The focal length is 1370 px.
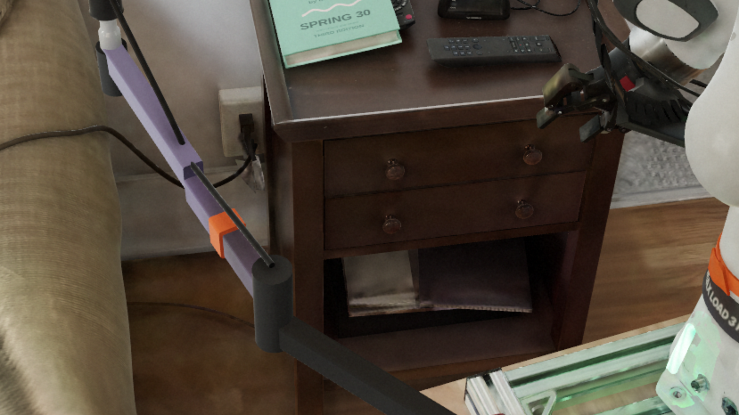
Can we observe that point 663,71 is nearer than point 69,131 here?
Yes

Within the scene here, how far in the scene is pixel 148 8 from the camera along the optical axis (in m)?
2.107

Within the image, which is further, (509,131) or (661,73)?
(509,131)

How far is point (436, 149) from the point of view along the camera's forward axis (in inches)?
71.34

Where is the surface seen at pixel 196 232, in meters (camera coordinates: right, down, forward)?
(-0.307, 0.045, 2.447)

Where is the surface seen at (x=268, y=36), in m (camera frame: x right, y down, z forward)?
(-0.135, -0.228, 1.839)

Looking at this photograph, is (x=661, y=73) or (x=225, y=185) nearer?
(x=661, y=73)

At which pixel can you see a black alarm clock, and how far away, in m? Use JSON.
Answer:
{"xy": [482, 1], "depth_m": 1.887}

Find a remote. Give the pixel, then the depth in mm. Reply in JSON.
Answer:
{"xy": [480, 55], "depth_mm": 1815}

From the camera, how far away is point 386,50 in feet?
6.088

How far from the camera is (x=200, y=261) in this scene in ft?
8.105

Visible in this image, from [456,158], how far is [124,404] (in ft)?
2.030

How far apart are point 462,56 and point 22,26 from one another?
56.5cm

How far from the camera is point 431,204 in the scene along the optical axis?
6.177 ft

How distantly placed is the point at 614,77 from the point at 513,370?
0.346m

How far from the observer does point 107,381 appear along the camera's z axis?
4.609 ft

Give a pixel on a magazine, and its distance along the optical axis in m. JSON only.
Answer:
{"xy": [411, 308], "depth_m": 2.132}

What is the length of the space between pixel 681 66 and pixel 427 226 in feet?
1.737

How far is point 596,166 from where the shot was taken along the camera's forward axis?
6.190 feet

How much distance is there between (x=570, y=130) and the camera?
1832 millimetres
